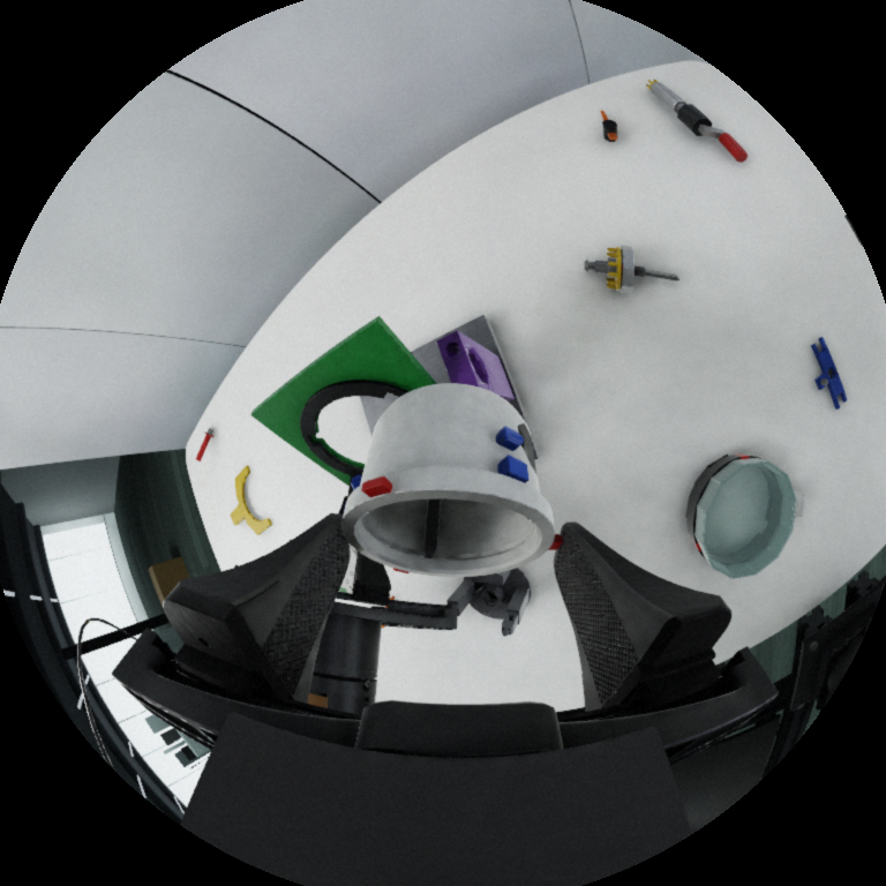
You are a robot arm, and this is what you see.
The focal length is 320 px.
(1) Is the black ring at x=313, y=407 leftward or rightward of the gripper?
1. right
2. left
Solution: 2.
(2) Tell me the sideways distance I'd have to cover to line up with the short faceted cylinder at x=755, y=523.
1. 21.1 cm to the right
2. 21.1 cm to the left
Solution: 1.
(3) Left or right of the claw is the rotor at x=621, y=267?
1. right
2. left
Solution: 1.
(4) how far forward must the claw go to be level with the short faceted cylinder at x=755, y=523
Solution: 2.2 cm
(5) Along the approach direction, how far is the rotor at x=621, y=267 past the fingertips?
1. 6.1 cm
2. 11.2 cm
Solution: 2.
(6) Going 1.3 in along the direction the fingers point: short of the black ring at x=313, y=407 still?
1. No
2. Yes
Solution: 2.
